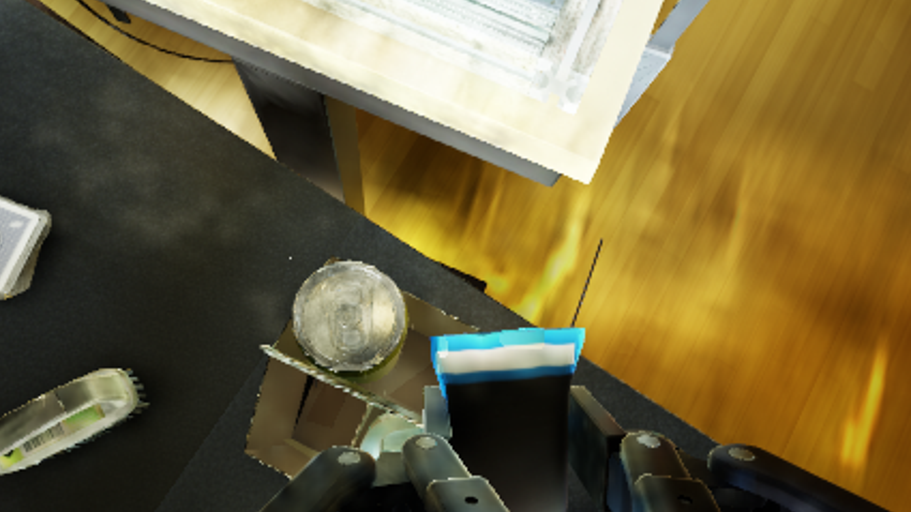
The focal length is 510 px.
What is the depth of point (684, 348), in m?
1.171
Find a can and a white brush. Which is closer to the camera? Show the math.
Can: pixel (365, 320), depth ≈ 24.9 cm
White brush: pixel (76, 399), depth ≈ 31.4 cm
Depths: 24.9 < 31.4
Closer: can
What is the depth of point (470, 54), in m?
0.368
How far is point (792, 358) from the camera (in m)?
1.181
